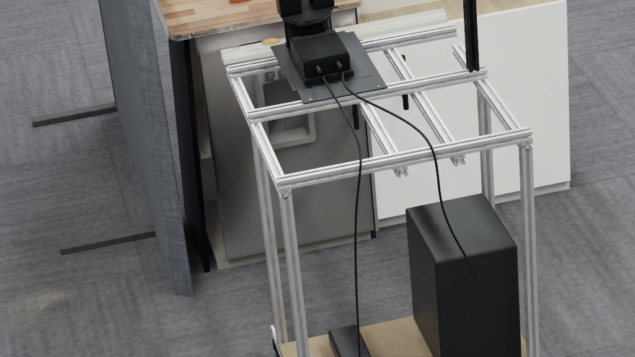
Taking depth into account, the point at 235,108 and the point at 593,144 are 3.2 feet apart.
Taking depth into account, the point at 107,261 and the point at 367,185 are 2.0 feet apart.
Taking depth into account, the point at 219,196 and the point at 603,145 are 3.3 feet apart.
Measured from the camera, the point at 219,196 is 12.8 feet away.
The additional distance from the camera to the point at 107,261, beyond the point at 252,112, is 2.4 feet.
